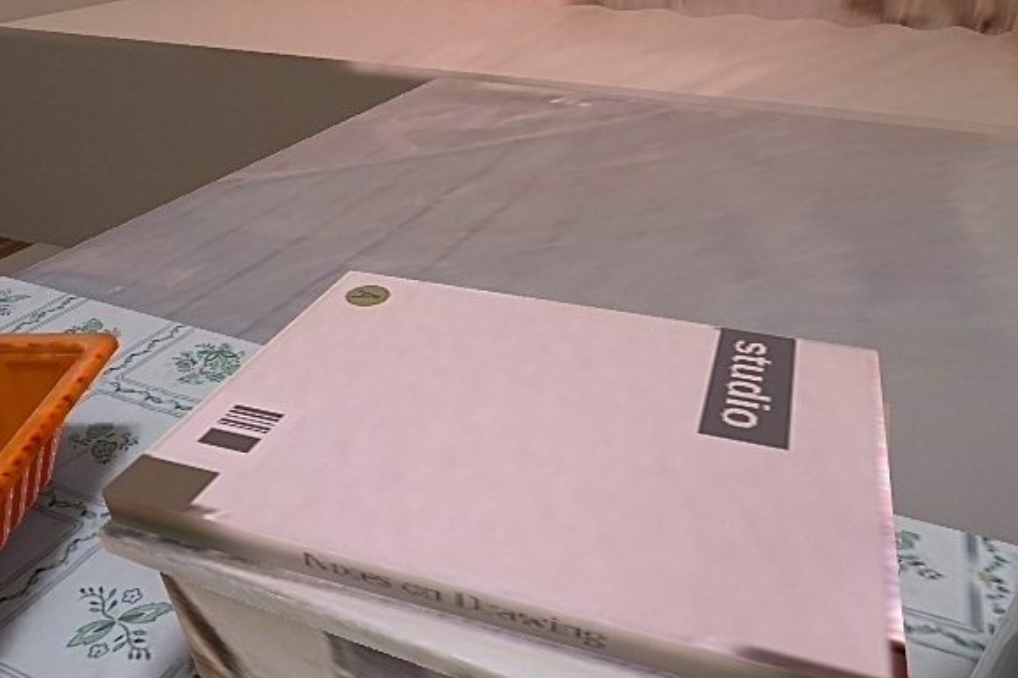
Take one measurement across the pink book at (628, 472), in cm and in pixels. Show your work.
Real span ≈ 23.3 cm
Opposite edges: (239, 368), (896, 545)
Span in the image = √((896 - 239)² + (545 - 368)²) = 680 px
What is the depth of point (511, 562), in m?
0.22
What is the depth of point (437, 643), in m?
0.21
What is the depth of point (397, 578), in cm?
21.7
